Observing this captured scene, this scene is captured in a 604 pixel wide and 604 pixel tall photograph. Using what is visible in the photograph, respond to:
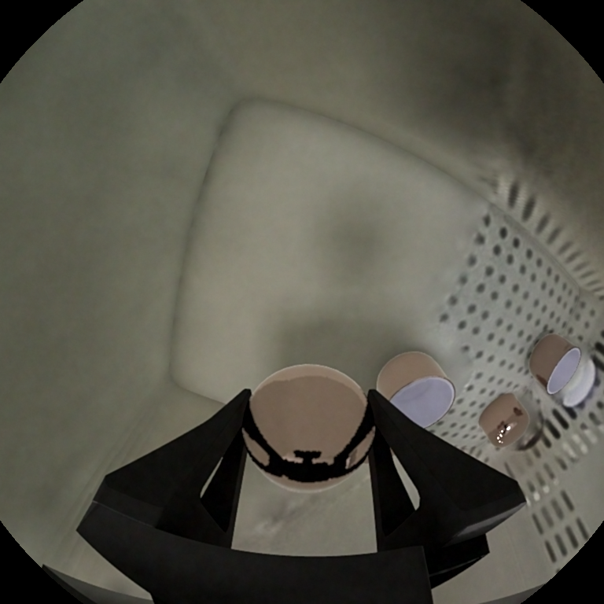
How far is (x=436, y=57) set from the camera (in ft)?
0.149

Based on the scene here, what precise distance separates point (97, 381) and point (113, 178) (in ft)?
0.317

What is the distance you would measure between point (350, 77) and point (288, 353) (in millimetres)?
177

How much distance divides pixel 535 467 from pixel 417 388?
195mm

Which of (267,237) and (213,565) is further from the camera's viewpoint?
(267,237)

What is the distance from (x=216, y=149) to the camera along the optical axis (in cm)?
13.6

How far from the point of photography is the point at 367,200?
14.9cm

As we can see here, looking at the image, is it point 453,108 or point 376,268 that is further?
point 376,268

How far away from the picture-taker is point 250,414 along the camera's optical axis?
3.42 inches

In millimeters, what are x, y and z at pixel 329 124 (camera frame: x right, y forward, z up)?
(17, 131, 108)

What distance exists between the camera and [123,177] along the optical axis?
75 millimetres

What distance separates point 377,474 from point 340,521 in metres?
0.115

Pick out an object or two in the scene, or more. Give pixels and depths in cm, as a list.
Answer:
- shiny copper cap (308, 403): 8.6 cm

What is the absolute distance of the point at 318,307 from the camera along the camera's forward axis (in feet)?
0.578

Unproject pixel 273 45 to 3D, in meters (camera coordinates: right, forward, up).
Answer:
(-0.011, 0.065, 0.102)

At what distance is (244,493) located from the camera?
0.143 meters

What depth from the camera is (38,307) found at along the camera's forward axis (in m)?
0.054

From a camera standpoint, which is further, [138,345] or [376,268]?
[376,268]
